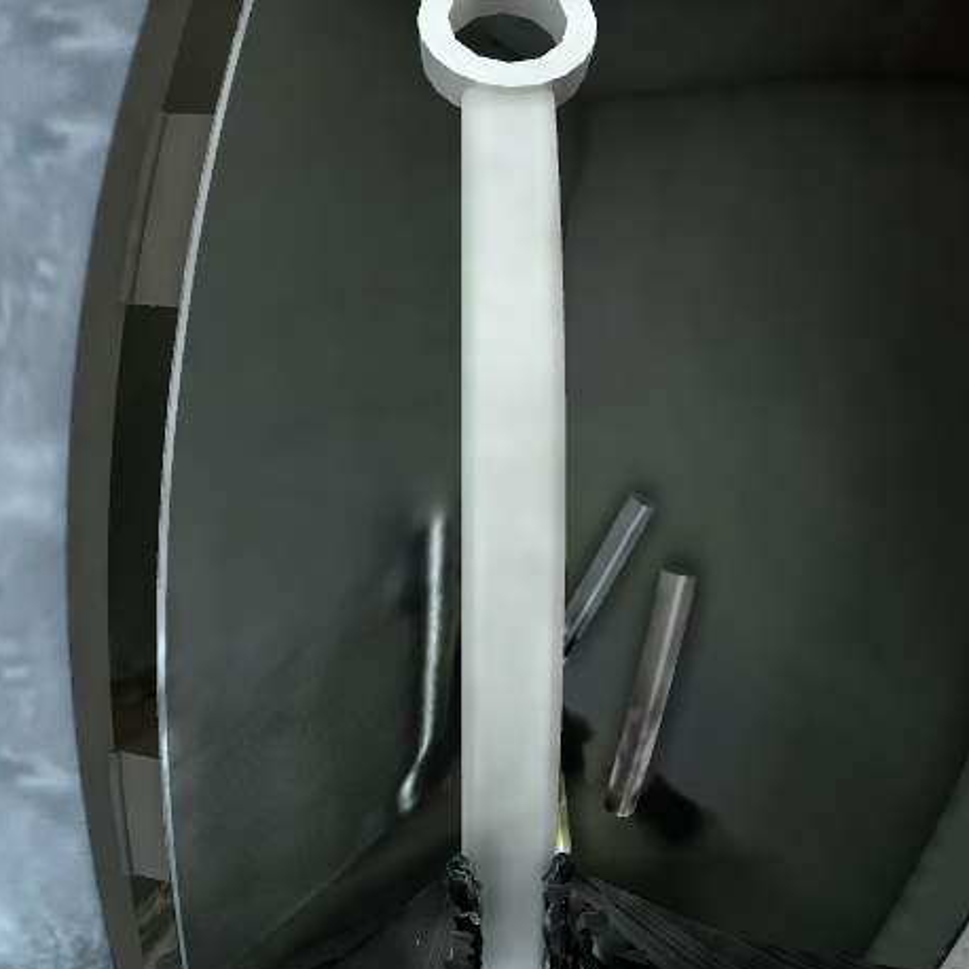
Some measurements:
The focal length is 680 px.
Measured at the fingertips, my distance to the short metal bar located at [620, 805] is 214 millimeters.
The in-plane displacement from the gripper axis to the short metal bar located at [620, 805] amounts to 60 millimeters right and 80 millimeters down.
